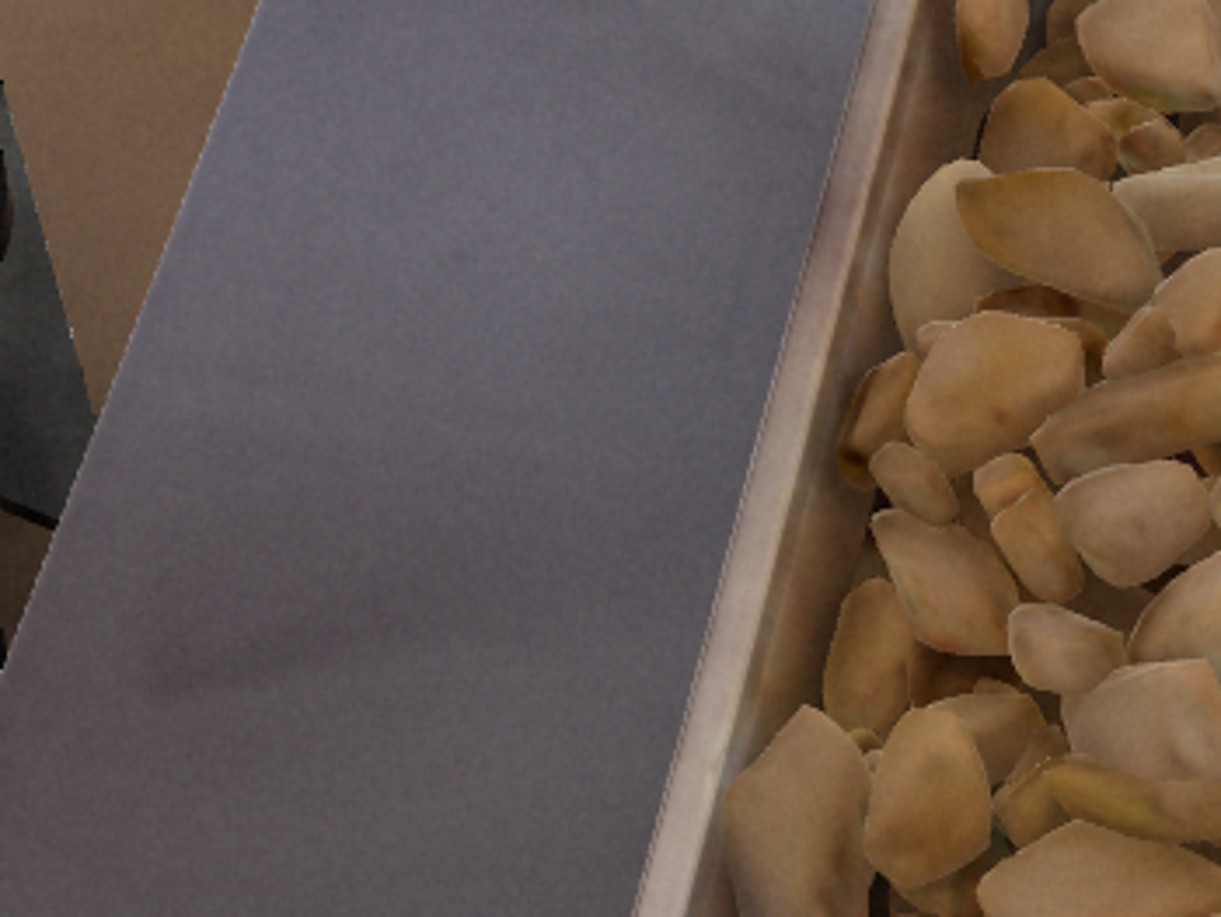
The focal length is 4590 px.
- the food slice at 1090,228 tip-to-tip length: 44 mm.
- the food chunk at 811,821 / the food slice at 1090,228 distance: 135 mm.
